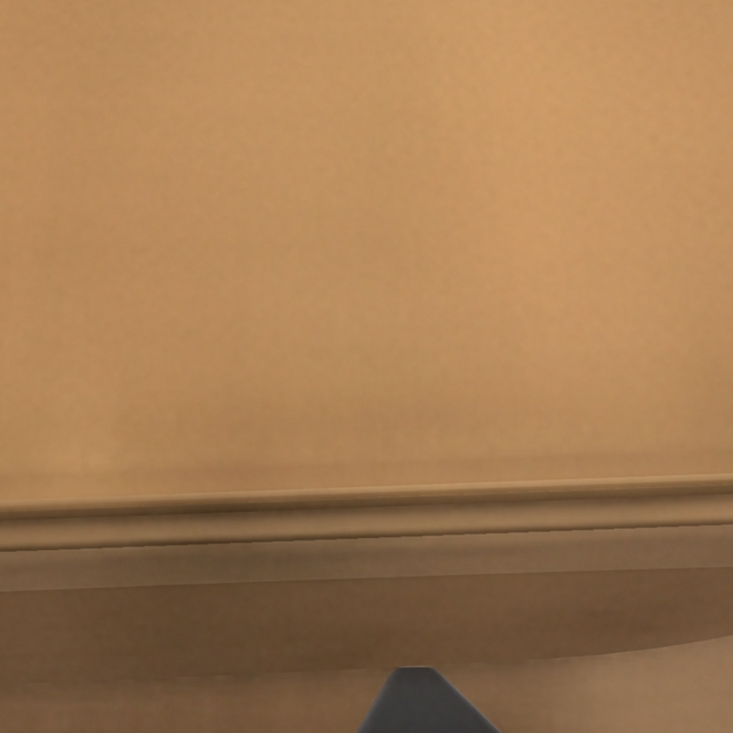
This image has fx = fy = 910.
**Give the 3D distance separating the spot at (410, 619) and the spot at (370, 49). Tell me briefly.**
I get 6.7 cm.

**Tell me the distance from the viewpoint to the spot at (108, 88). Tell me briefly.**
Somewhere near 9.8 cm.

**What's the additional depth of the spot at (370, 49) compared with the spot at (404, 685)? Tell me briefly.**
Around 2.1 cm deeper.

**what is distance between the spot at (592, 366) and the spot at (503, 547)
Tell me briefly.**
Looks like 1.9 cm.

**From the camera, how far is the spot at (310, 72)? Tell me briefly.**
Looks like 9.9 cm.

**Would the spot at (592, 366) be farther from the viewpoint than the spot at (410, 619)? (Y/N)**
N

